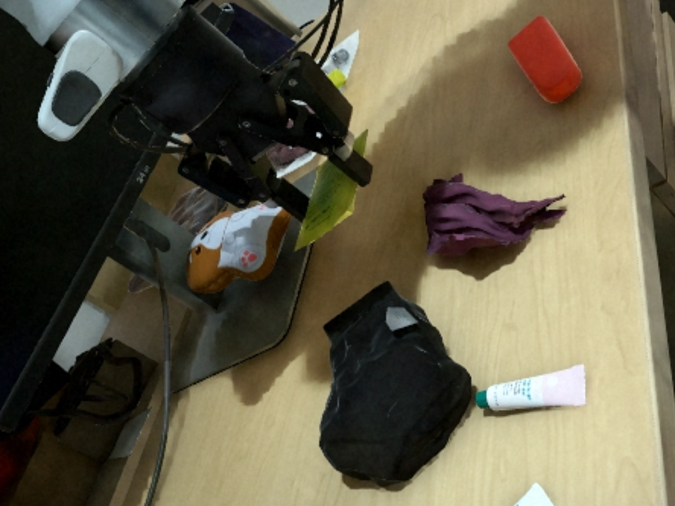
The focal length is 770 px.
What is the depth value of the yellow-green packet at x=332, y=210? Answer in a sentence.
=> The yellow-green packet at x=332, y=210 appears at a camera distance of 559 mm.
Looking at this photo, is the maroon cloth at x=459, y=219 farther from the camera than the small white tube at x=563, y=391?
=> yep
Now find how far the red elongated case at x=555, y=70 is from the surface at x=35, y=476. Answer in a sentence.
=> The red elongated case at x=555, y=70 lies at a distance from the surface at x=35, y=476 of about 622 mm.
